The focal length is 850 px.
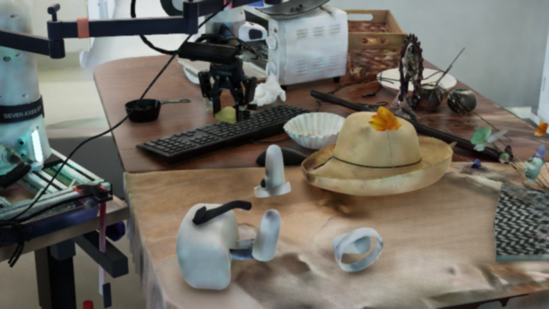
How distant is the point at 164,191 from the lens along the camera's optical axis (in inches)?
69.45

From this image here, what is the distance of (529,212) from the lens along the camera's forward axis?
5.421 ft

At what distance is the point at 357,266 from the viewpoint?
4.793ft

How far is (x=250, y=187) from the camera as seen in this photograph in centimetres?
178.4

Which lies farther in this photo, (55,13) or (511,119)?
(511,119)

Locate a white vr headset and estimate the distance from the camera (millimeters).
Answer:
(202, 270), 1384 millimeters

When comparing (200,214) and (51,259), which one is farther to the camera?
(51,259)

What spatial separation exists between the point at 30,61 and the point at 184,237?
643 millimetres

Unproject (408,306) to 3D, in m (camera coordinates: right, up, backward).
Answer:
(0.215, -0.243, -1.368)

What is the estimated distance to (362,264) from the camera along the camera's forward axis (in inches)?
57.61

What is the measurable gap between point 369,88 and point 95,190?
3.180ft

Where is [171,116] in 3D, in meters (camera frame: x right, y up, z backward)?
(-0.264, 0.096, -2.181)

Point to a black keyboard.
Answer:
(189,148)

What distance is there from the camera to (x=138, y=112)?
2.116 m

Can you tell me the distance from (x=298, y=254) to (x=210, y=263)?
0.679 feet

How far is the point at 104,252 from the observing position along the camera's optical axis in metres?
1.763

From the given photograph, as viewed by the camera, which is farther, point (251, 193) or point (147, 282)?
point (251, 193)

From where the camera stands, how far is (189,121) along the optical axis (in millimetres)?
2148

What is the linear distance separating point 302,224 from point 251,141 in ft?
1.450
